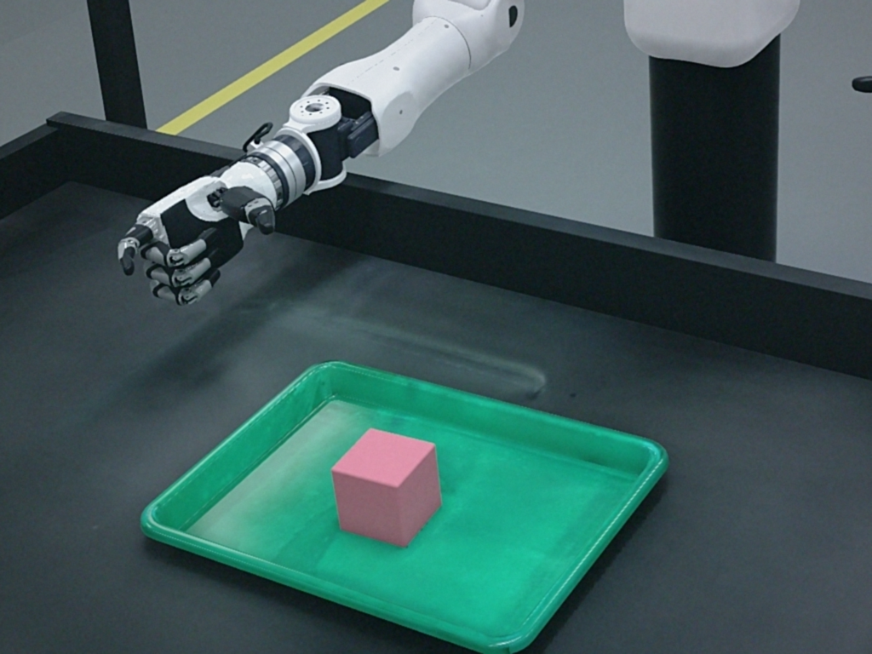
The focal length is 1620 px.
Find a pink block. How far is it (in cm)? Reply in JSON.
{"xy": [393, 511], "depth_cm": 120.5}
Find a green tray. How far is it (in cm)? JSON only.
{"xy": [565, 479], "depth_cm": 127.6}
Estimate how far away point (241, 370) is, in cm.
146.9
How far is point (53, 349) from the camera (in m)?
1.532
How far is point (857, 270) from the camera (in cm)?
285.6
